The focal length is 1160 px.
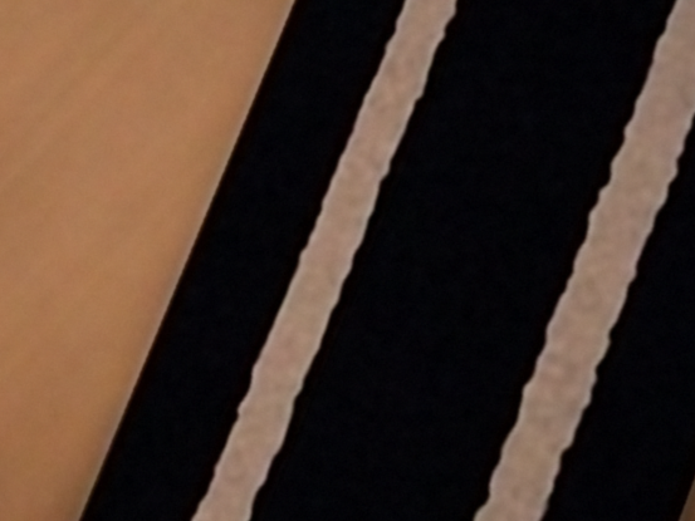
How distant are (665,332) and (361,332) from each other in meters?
0.027

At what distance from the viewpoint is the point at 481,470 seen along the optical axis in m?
0.103

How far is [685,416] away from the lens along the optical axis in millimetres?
102

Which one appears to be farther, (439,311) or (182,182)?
(182,182)

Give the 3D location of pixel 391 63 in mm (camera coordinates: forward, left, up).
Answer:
(113, -4, 19)

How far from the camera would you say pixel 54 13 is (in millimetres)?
159

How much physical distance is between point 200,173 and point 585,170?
58 millimetres

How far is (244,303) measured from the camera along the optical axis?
4.33 inches

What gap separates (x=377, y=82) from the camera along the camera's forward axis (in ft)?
0.370

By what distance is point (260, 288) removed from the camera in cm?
11.0

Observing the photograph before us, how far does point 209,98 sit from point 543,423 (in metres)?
0.070

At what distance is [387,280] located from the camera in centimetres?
10.8

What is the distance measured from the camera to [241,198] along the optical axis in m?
0.112

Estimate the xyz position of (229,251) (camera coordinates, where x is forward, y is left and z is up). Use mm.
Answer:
(111, 11, 1)

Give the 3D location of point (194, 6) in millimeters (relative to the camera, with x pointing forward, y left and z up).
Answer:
(155, 21, 34)

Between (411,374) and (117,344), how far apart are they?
5.4 cm

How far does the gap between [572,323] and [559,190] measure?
0.012 meters

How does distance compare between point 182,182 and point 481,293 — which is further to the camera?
point 182,182

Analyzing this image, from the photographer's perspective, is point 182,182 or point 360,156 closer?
point 360,156

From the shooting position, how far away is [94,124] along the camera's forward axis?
154 millimetres
